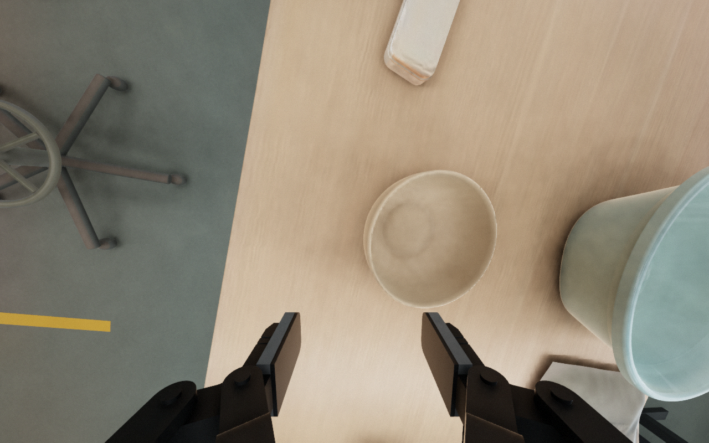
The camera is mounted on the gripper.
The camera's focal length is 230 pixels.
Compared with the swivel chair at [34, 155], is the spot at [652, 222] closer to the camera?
Yep.
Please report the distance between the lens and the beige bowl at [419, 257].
209 mm.
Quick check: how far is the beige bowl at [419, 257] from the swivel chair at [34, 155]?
964 mm.
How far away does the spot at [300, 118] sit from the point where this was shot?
177 mm.
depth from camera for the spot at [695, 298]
259 mm.
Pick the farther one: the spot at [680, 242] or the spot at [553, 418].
The spot at [680, 242].
